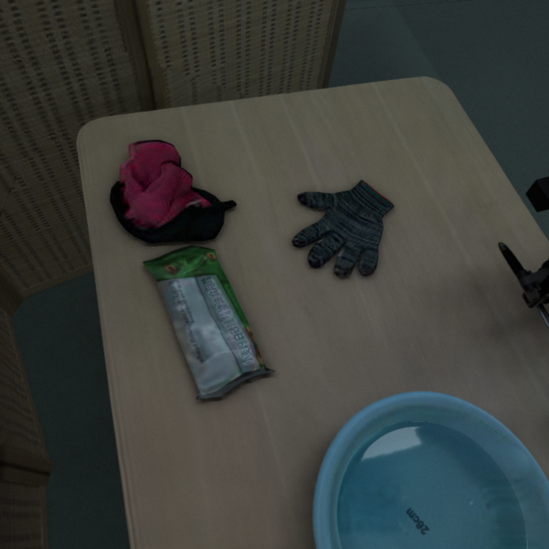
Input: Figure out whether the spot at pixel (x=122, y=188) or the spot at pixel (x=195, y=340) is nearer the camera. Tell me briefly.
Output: Pretty sure it's the spot at pixel (x=195, y=340).
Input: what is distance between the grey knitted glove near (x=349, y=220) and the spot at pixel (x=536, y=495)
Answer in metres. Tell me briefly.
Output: It's about 0.422 metres.
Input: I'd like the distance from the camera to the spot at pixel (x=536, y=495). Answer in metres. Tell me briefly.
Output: Maybe 0.496 metres.
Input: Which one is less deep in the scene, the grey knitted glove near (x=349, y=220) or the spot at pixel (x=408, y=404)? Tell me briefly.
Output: The nearer one is the spot at pixel (x=408, y=404).
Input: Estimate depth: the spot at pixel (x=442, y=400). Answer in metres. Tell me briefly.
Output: The camera is 0.529 metres from the spot at pixel (x=442, y=400).
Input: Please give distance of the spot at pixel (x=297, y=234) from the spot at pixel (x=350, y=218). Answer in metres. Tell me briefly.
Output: roughly 0.090 metres
